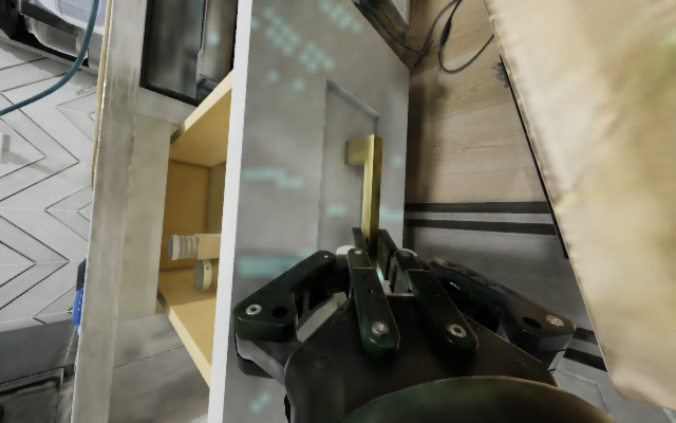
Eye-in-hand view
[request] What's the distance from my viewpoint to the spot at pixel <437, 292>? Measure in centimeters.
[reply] 8.9 centimeters.
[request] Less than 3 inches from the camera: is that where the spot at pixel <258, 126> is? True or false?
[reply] False.
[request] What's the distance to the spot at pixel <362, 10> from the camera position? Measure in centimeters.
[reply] 67.2 centimeters.
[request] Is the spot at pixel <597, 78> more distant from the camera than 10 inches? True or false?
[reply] False.
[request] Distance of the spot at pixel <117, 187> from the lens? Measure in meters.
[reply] 0.276 meters.
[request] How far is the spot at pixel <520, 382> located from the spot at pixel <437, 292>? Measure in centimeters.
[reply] 5.2 centimeters.
